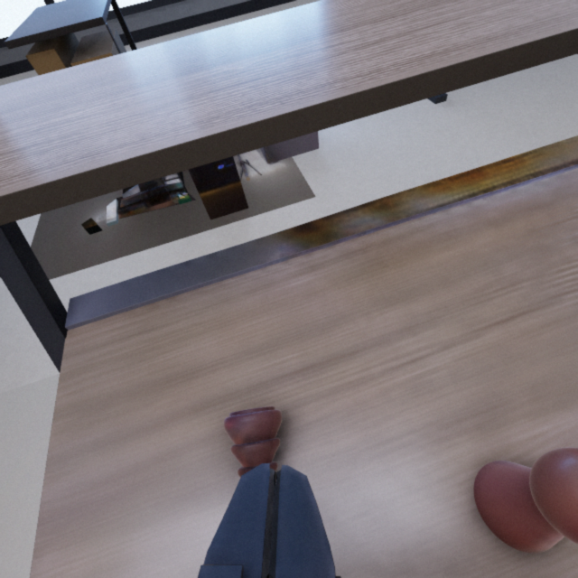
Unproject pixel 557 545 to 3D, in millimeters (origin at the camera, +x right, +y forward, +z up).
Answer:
(128, 147, -122)

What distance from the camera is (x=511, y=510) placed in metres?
0.139

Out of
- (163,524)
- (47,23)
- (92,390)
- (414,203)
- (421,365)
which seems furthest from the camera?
(47,23)

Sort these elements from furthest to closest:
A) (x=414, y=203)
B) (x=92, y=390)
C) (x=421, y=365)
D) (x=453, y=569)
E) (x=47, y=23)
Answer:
(x=47, y=23), (x=414, y=203), (x=92, y=390), (x=421, y=365), (x=453, y=569)

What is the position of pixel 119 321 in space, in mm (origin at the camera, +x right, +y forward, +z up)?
(-144, 262, -28)

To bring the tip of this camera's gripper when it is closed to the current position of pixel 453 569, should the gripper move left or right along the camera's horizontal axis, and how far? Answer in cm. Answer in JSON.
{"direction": "right", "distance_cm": 8.4}

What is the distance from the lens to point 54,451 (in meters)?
0.205

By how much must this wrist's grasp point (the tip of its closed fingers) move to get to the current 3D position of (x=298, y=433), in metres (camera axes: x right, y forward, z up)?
(0.011, 0.076, -0.015)

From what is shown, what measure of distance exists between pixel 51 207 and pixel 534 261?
332 mm

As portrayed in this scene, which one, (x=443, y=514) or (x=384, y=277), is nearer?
(x=443, y=514)

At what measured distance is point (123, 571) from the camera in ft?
0.536

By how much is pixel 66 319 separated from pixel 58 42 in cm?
140.1

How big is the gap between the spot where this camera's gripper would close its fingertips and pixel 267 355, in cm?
11.3

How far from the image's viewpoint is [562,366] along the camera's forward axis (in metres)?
0.193

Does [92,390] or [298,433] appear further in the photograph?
[92,390]

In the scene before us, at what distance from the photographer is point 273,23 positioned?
27.3 cm

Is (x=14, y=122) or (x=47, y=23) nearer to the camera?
(x=14, y=122)

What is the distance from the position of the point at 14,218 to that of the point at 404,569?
271 millimetres

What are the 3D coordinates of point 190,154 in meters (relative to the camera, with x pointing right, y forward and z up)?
(-0.055, 0.171, 0.075)

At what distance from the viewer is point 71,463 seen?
199 millimetres

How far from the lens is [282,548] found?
8.3 cm

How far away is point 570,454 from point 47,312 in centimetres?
33.2

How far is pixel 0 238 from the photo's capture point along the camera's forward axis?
9.09 inches

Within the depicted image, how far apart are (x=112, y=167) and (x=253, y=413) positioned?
0.501 ft

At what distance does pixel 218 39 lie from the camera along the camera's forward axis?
0.267m

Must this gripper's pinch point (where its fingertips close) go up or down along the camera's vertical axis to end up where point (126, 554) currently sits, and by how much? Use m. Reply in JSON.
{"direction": "down", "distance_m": 0.069}

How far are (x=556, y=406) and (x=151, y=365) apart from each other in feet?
0.876
